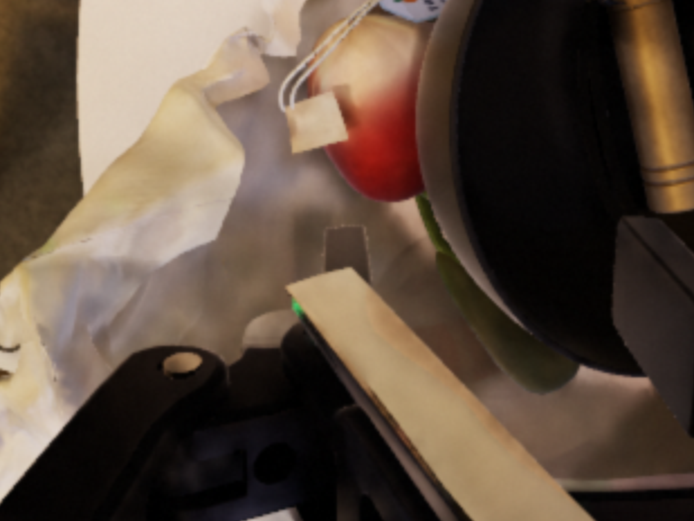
The surface at (234, 162) and the small torch at (641, 30) sit about 16.0 cm from each other.
In camera coordinates, the small torch at (641, 30) has a depth of 33.5 cm.
In terms of distance to the camera, between the surface at (234, 162) and the surface at (124, 517) the larger belongs to the surface at (234, 162).
In camera coordinates, the surface at (131, 394) has a depth of 11.4 cm.
By my estimate, the surface at (430, 504) is 9.0 cm from the camera.
The distance between the lens and the surface at (270, 189) is 39.4 cm.
